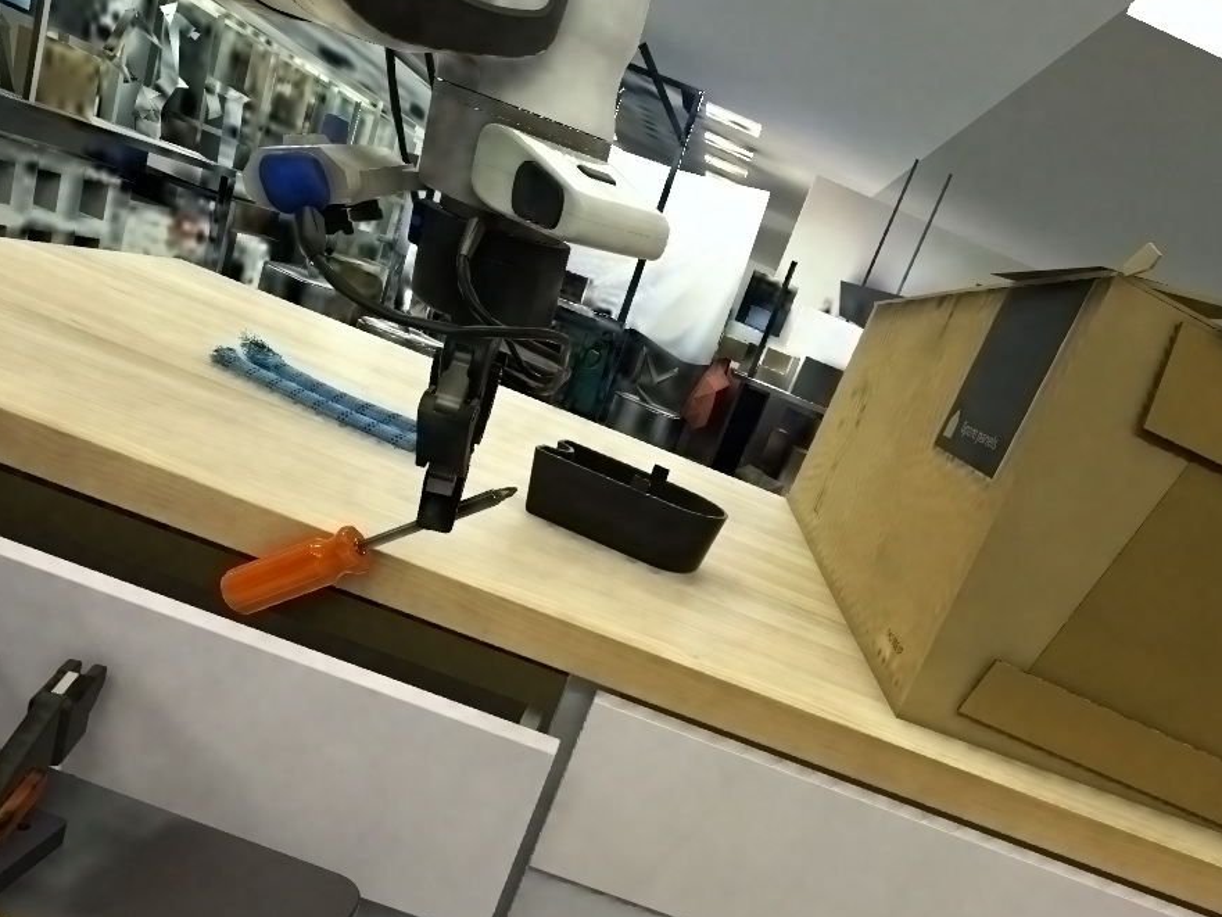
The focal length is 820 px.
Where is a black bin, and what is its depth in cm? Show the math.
Position in the image: (649, 501)
Endpoints: (532, 463), (714, 540)
Size in pixels = sqrt((714 - 532)^2 + (540 - 463)^2) = 198 px
True size: about 17.0 cm
Distance from the camera = focal length * true size / size in pixels = 820 * 17.0 / 198 = 70.4 cm
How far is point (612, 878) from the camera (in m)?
0.581
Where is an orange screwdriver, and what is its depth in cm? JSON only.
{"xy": [269, 584], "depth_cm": 49.2}
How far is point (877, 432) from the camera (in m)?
0.932
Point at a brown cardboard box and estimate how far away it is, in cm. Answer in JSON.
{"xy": [1090, 476], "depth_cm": 56.1}
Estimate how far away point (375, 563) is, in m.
0.531
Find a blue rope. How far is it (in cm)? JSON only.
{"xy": [276, 383], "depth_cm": 76.9}
